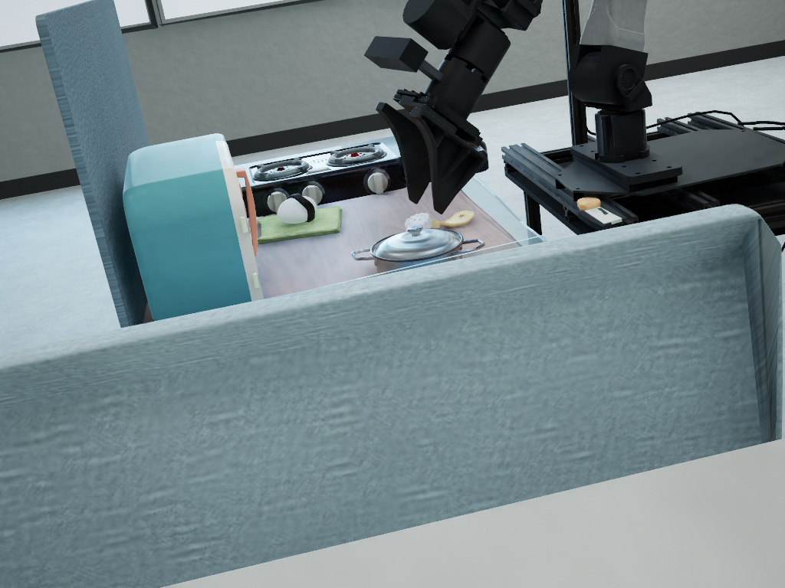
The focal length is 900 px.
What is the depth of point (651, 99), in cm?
110.9
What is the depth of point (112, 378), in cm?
63.4
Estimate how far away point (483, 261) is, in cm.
62.2
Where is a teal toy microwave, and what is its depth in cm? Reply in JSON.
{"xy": [179, 195], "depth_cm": 84.8}
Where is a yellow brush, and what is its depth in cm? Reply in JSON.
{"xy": [454, 221], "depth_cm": 108.5}
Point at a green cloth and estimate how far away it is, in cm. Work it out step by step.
Position in the image: (320, 227)
Edges: (260, 230), (341, 218)
Apparent span = √((341 - 260)² + (230 - 218)²) = 82 px
Real span ≈ 10.5 cm
Depth = focal length × real span / apparent span = 900 × 10.5 / 82 = 115.2 cm
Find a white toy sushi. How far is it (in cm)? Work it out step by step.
Position in the image: (307, 209)
Edges: (278, 208), (316, 208)
Apparent span = 316 - 278 = 38 px
Real span ≈ 4.9 cm
Depth = focal length × real span / apparent span = 900 × 4.9 / 38 = 116.1 cm
